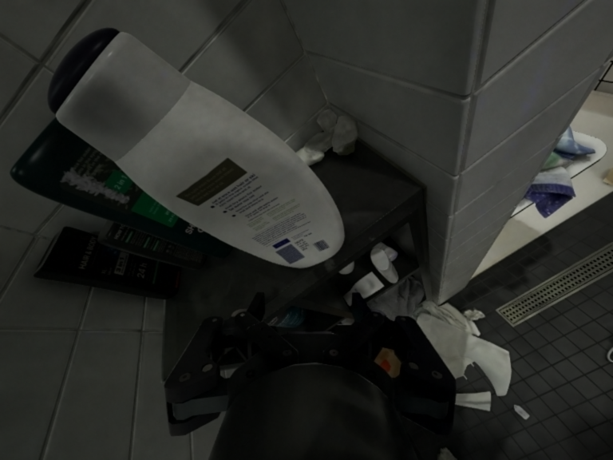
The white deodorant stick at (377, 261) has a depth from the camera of 0.38 m.
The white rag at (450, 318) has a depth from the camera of 0.84 m.
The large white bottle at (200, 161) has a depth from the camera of 0.11 m.
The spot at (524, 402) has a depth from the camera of 0.69 m.
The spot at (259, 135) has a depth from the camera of 0.12 m.
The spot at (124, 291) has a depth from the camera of 0.32 m.
